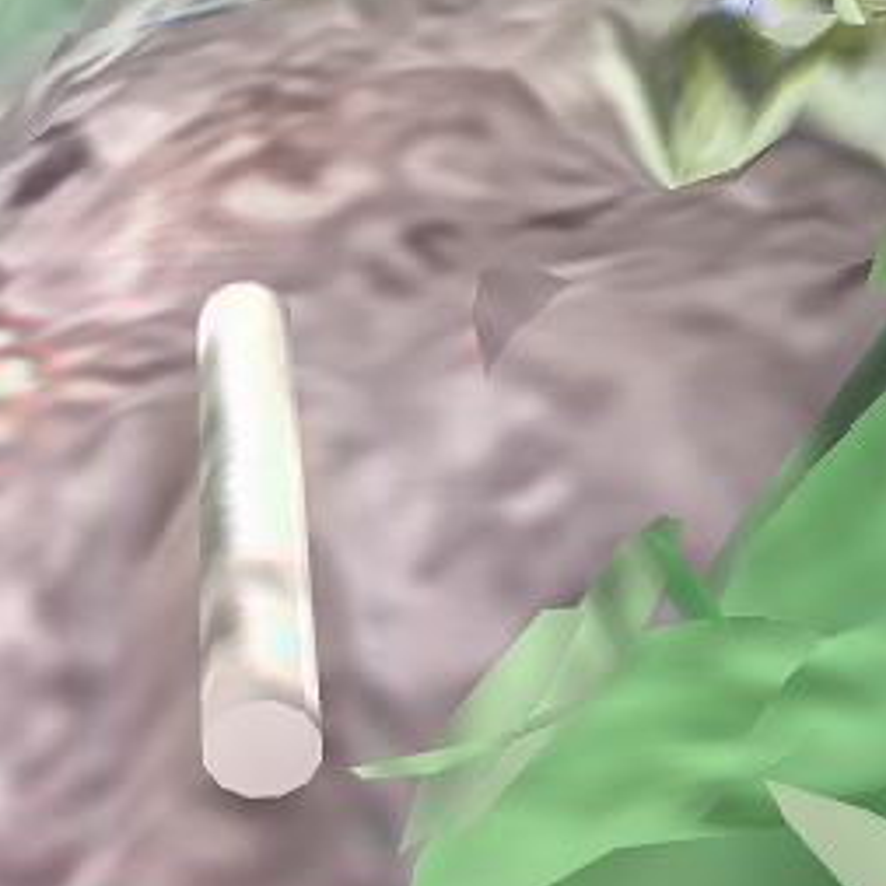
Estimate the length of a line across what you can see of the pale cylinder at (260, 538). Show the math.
True size ≈ 1.3 cm
Opposite edges: (200, 542), (307, 536)
Size in the image = √((307 − 200)² + (542 − 536)²) = 107 px
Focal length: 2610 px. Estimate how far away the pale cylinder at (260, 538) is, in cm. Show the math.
Depth = focal length × true size / size in the image = 2610 × 1.3 / 107 = 31.7 cm
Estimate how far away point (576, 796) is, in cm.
27.9
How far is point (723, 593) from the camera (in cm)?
31.7
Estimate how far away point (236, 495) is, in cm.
32.0
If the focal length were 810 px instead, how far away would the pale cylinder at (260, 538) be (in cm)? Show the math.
Depth = focal length × true size / size in the image = 810 × 1.3 / 107 = 9.8 cm
